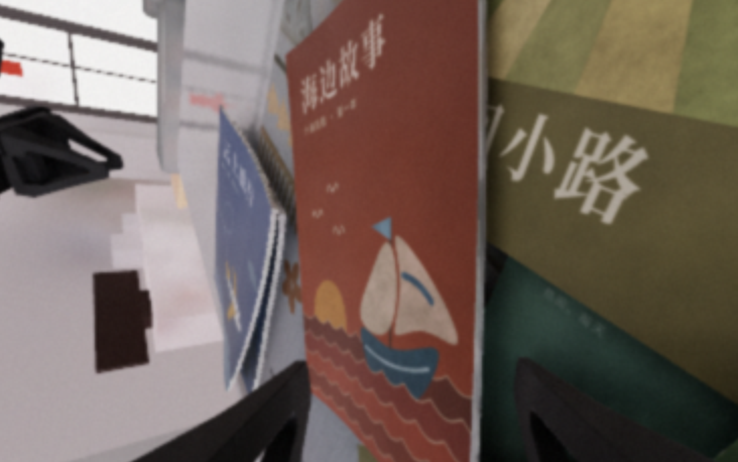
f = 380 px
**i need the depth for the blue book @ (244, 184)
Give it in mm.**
350 mm

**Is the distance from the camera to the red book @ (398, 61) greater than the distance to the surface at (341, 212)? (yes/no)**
no

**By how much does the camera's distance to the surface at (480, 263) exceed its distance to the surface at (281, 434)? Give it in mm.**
23 mm

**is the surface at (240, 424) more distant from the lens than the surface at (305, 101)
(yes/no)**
no

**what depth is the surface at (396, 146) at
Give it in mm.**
165 mm

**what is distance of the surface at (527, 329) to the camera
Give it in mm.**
114 mm

